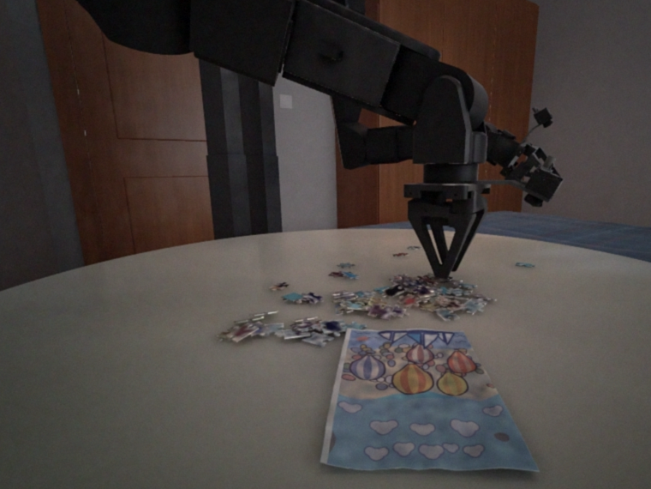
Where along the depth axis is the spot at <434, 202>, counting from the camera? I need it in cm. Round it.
37 cm.
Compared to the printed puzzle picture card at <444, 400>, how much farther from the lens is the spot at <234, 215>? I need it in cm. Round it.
59 cm.
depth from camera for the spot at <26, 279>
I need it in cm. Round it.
148 cm.
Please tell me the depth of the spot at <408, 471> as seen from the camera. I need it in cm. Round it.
15 cm.
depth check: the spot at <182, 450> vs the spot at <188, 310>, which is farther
The spot at <188, 310>.
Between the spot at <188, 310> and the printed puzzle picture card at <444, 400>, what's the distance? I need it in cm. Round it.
25 cm.
